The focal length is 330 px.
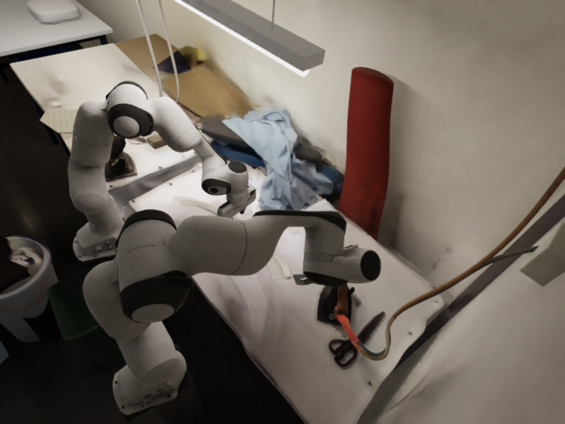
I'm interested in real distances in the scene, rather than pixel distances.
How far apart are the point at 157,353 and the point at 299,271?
1.343 ft

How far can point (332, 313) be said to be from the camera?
1.257m

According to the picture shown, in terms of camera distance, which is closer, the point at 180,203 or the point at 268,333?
the point at 268,333

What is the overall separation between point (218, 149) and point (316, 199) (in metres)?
0.579

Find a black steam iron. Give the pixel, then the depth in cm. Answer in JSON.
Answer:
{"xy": [330, 297], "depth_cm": 130.8}

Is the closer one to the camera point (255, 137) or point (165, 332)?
point (165, 332)

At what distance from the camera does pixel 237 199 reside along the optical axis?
51.75 inches

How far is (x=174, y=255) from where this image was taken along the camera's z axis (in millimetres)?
574

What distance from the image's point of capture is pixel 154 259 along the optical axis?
1.846 feet

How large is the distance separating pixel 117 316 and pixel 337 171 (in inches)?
51.49

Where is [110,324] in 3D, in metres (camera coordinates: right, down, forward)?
(-0.335, 0.221, 0.646)

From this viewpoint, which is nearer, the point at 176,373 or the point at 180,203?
the point at 176,373

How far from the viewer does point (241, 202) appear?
4.381 feet

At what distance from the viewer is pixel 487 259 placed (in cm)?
77.4

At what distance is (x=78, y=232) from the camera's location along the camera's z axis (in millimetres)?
1316

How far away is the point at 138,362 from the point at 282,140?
1161 mm

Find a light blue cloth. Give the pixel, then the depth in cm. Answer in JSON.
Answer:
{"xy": [277, 148], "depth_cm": 159.2}

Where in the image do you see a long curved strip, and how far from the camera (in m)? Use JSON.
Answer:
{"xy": [175, 199], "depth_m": 1.588}

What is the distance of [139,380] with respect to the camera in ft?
2.481

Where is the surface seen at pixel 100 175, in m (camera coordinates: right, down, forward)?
(-0.624, -0.125, 1.135)
